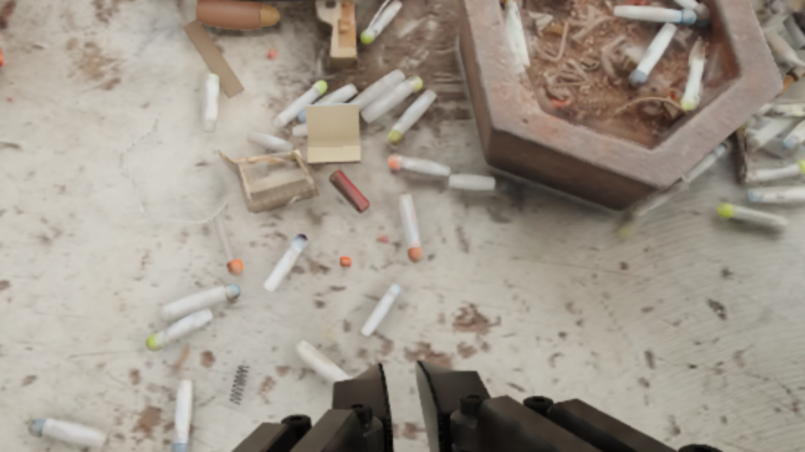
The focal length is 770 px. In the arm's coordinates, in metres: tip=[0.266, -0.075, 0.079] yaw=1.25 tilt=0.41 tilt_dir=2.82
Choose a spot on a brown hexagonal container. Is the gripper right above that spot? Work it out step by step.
Brown hexagonal container: at (554, 105)
Where the gripper would land: (393, 386)
Gap right in the picture ≈ 0.067 m
Gap up in the picture ≈ 0.094 m
Picture right, in the arm's axes = (cos(yaw), sin(yaw)) = (cos(1.25), sin(1.25)) = (0.315, 0.949)
Picture up, in the arm's axes = (-sin(yaw), cos(yaw)) = (-0.949, 0.315)
Move = gap right × picture right + gap up × picture up = 0.067 × (0.315, 0.949) + 0.094 × (-0.949, 0.315) = (-0.068, 0.093) m
Target = tip + move = (0.266, -0.075) + (-0.068, 0.093) = (0.198, 0.018) m
Distance to move = √((-0.068)² + 0.093²) = 0.115 m
Lined up (within 0.02 m)? 0.115 ≥ 0.02, so no
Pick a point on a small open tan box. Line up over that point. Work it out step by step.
Small open tan box: at (289, 174)
Where the gripper would land: (393, 386)
Gap right in the picture ≈ -0.035 m
Gap up in the picture ≈ 0.086 m
Picture right, in the arm's axes = (cos(yaw), sin(yaw)) = (cos(1.25), sin(1.25)) = (0.315, 0.949)
Picture up, in the arm's axes = (-sin(yaw), cos(yaw)) = (-0.949, 0.315)
Move = gap right × picture right + gap up × picture up = -0.035 × (0.315, 0.949) + 0.086 × (-0.949, 0.315) = (-0.093, -0.006) m
Target = tip + move = (0.266, -0.075) + (-0.093, -0.006) = (0.173, -0.081) m
Distance to move = √((-0.093)² + (-0.006)²) = 0.093 m
Already lined up (within 0.02 m)? 0.093 ≥ 0.02, so no
